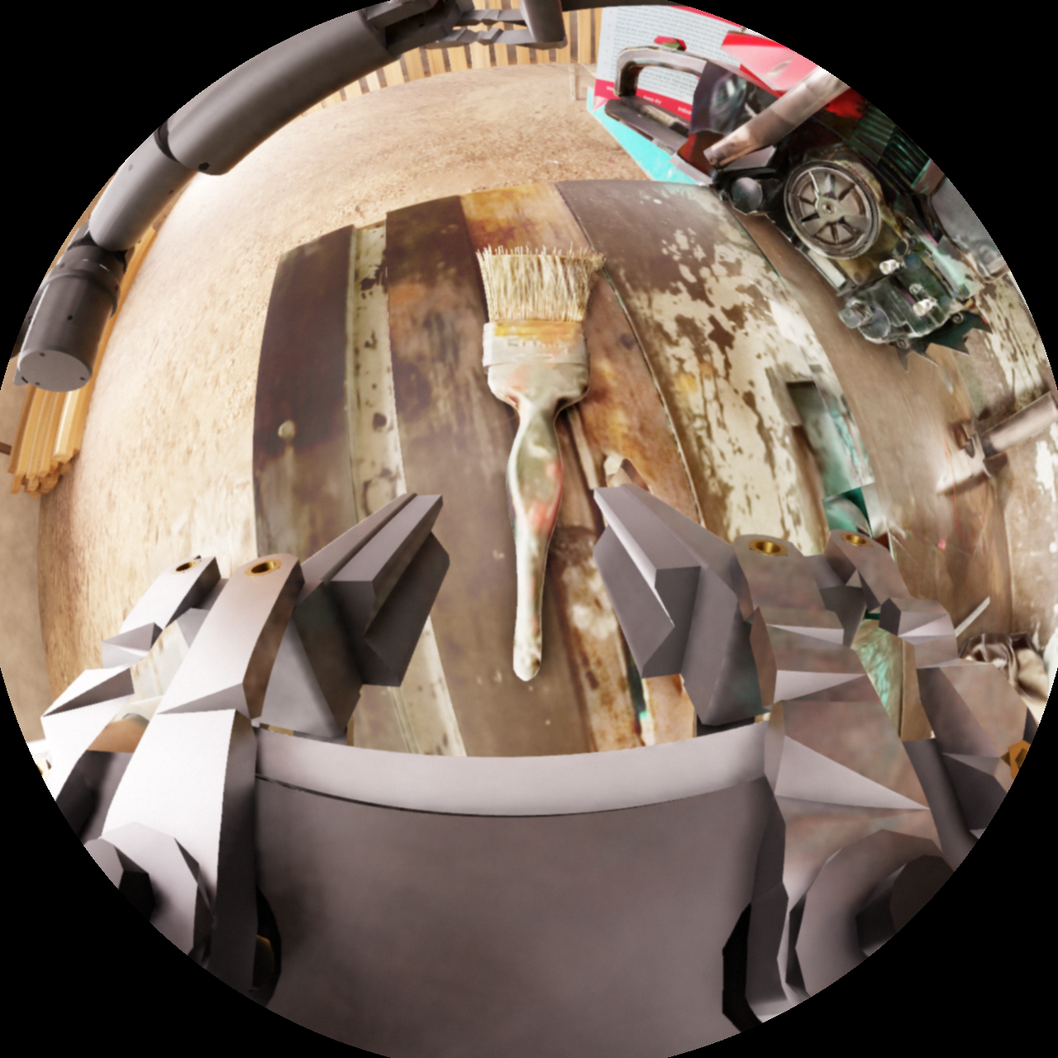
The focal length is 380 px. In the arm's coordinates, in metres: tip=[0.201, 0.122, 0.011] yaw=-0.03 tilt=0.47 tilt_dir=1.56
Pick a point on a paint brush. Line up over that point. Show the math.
Paint brush: at (555, 298)
Going straight down, the gripper lands at: (524, 542)
Offset right in the picture ≈ 0.020 m
Offset up in the picture ≈ 0.126 m
Picture right, in the arm's axes = (cos(yaw), sin(yaw)) = (cos(-0.03), sin(-0.03)) = (1.000, -0.030)
Picture up, in the arm's axes = (-sin(yaw), cos(yaw)) = (0.030, 1.000)
Move = offset right × picture right + offset up × picture up = 0.020 × (1.000, -0.030) + 0.126 × (0.030, 1.000) = (0.024, 0.125) m
Goal = tip + move = (0.201, 0.122) + (0.024, 0.125) = (0.225, 0.247) m
Distance to move = √(0.024² + 0.125²) = 0.127 m
Lined up before the move (within 0.02 m)? 0.127 ≥ 0.02, so no
